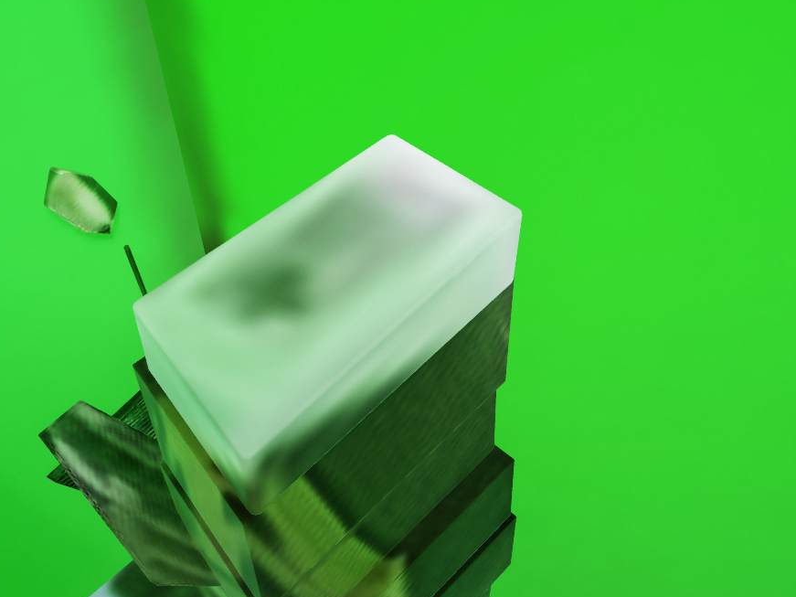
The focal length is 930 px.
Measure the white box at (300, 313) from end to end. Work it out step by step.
Physical size ≈ 18.1 cm
Endpoints: (184, 420), (455, 171)
Size in the image = √((455 - 184)² + (420 - 171)²) = 368 px
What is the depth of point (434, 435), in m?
0.507
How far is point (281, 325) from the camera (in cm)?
41.7
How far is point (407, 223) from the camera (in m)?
0.444
